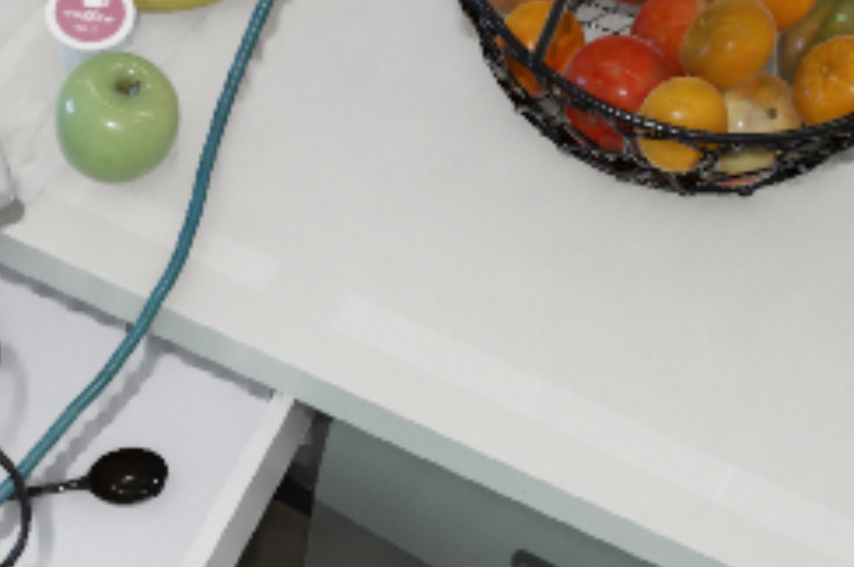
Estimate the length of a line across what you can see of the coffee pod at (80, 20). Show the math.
Actual span ≈ 4.9 cm
Endpoints: (52, 32), (132, 1)
Apparent span = √((132 − 52)² + (32 − 1)²) = 86 px
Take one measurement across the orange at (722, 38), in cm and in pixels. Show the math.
Actual span ≈ 4.8 cm
Endpoints: (698, 14), (757, 73)
Apparent span = √((757 − 698)² + (73 − 14)²) = 83 px
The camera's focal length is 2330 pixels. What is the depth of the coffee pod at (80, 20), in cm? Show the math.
Depth = focal length × actual span ÷ apparent span = 2330 × 4.9 ÷ 86 = 132.8 cm
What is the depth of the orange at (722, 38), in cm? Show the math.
Depth = focal length × actual span ÷ apparent span = 2330 × 4.8 ÷ 83 = 134.7 cm
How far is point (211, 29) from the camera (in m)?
1.38
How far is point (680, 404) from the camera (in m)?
1.30
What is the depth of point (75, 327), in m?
1.49
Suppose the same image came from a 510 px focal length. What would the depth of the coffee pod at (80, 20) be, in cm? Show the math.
Depth = focal length × actual span ÷ apparent span = 510 × 4.9 ÷ 86 = 29.1 cm
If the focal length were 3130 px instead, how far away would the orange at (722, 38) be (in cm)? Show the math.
Depth = focal length × actual span ÷ apparent span = 3130 × 4.8 ÷ 83 = 181.0 cm
